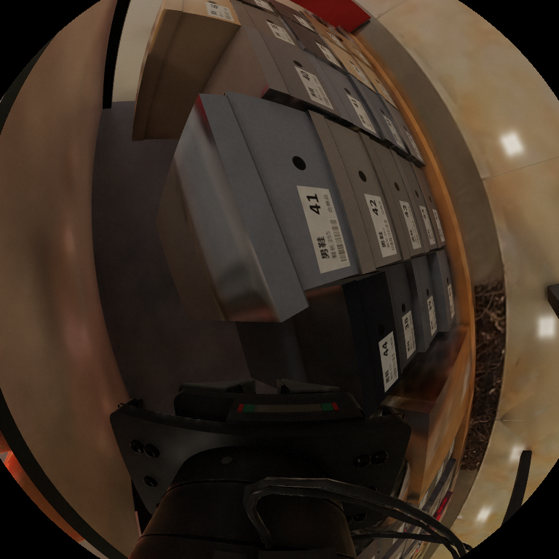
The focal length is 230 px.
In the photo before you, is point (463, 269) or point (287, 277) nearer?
point (287, 277)

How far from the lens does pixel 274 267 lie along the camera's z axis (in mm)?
168

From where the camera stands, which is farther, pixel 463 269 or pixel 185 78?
pixel 463 269

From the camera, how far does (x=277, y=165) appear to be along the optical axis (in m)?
0.190

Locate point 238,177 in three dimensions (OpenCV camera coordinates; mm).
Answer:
(-31, -78, 161)

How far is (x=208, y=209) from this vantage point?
0.650ft

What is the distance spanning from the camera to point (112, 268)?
58.5 centimetres

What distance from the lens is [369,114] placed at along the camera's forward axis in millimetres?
340

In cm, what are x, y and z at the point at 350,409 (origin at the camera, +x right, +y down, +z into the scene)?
(2.3, 4.3, 6.5)

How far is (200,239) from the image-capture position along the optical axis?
0.236 metres

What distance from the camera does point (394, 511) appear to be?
1.8cm

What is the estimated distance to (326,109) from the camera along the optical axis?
0.808 ft

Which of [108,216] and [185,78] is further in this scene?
[108,216]

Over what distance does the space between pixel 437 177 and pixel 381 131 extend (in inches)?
10.48

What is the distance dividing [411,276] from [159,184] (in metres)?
0.830

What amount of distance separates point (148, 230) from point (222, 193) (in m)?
0.642

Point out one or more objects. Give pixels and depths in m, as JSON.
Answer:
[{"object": "dark navy shoe box", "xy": [383, 327], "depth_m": 0.300}, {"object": "blue grey shoe box", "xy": [300, 206], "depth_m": 0.197}]

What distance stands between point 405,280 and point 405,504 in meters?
0.433
